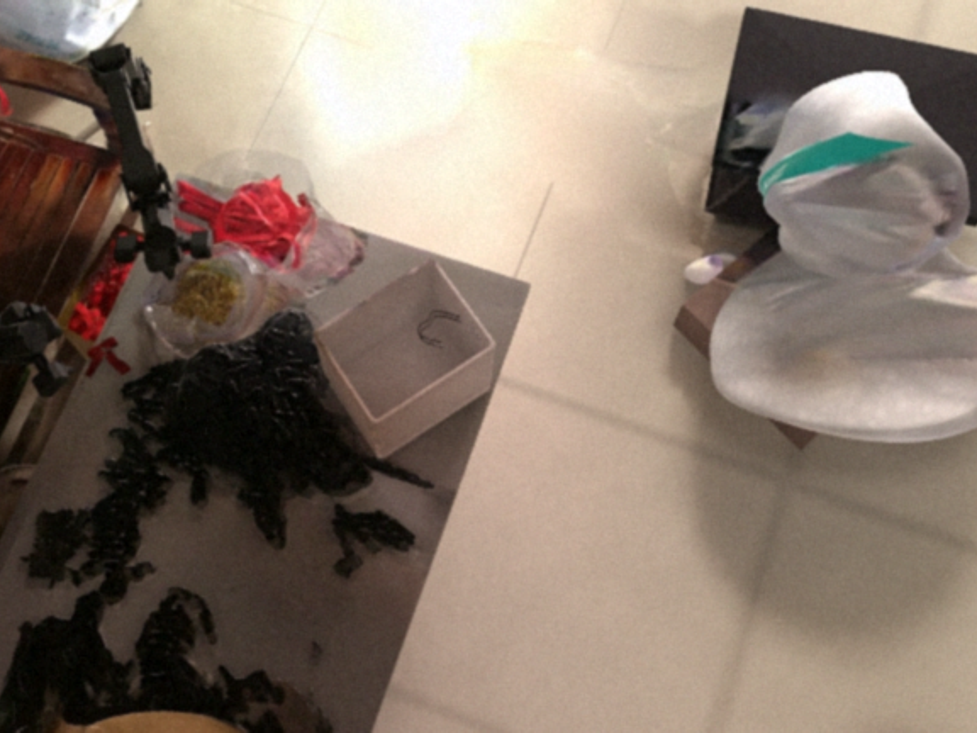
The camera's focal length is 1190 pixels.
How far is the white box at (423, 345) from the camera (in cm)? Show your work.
True size: about 31.2 cm
Opposite edges: (340, 400), (473, 313)
Apparent size = sqrt((473 - 340)^2 + (400 - 313)^2) = 159 px
Distance = focal length * true size / apparent size = 1190 * 31.2 / 159 = 233.5 cm
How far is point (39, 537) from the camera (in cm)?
229.2
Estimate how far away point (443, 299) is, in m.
2.333
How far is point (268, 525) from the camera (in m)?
2.292
